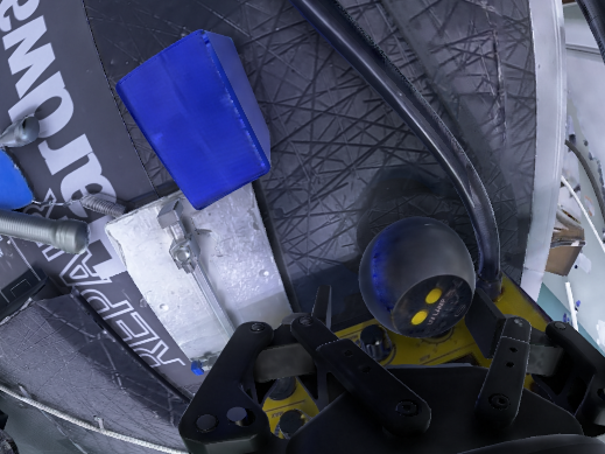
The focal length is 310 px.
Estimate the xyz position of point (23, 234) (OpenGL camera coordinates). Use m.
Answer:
(-0.155, 0.003, -0.125)

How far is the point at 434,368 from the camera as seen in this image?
84mm

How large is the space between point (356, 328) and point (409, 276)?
7.6 centimetres

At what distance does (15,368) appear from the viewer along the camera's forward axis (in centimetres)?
16.0

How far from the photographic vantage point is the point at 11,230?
123mm

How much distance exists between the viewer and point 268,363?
0.11 m

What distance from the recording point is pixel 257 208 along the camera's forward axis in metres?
0.15

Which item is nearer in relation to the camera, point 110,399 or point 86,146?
point 86,146

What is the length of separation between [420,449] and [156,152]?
0.11 m

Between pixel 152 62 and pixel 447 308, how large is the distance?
6.17 inches

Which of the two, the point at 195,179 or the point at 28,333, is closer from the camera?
the point at 195,179

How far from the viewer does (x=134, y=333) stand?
0.621 feet

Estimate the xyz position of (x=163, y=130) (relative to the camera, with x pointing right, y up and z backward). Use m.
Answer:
(-0.042, 0.030, -0.086)

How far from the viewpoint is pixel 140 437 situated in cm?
21.8

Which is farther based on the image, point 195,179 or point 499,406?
point 195,179

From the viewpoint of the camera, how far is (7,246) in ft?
0.47

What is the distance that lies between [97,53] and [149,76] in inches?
2.77
